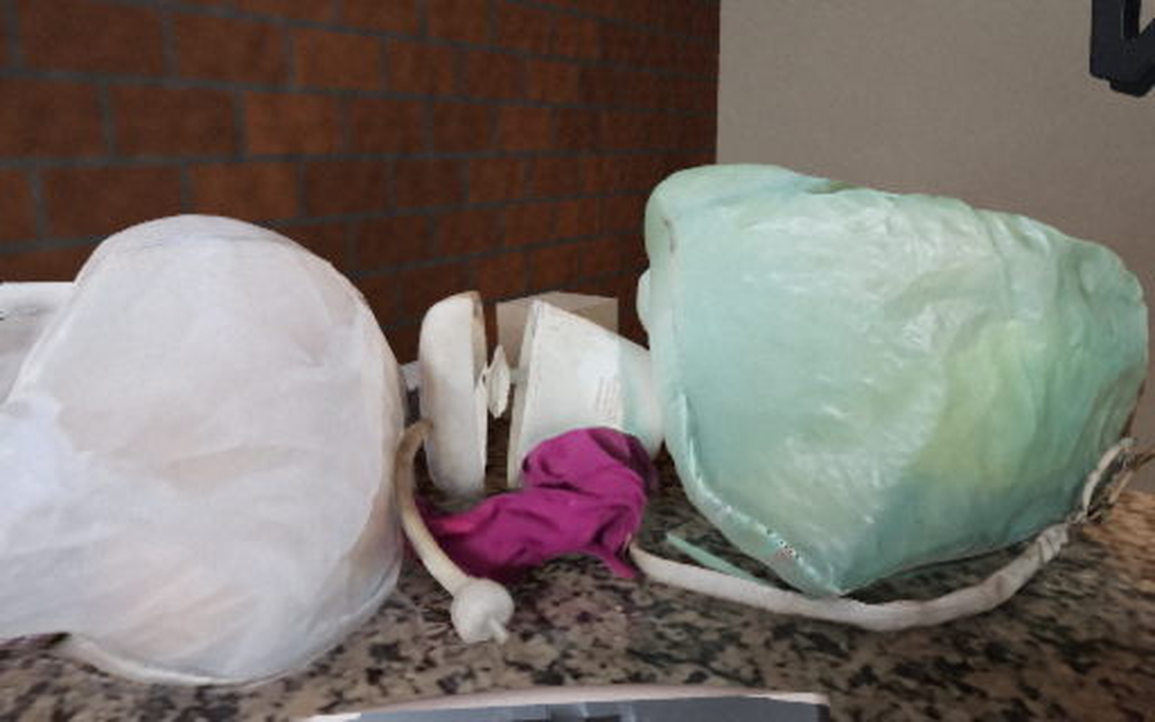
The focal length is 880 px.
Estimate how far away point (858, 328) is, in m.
0.403
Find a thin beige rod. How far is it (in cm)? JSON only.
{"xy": [483, 619], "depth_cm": 37.8}
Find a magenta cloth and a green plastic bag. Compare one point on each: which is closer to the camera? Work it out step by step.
Magenta cloth: pixel (612, 486), depth ≈ 48.5 cm
Green plastic bag: pixel (768, 323), depth ≈ 42.1 cm
Compare the depths: 42.1 < 48.5
Closer to the camera: green plastic bag
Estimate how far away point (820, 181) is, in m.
0.418
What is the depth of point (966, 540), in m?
0.427
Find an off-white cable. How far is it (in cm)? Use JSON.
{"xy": [946, 612], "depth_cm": 42.1}
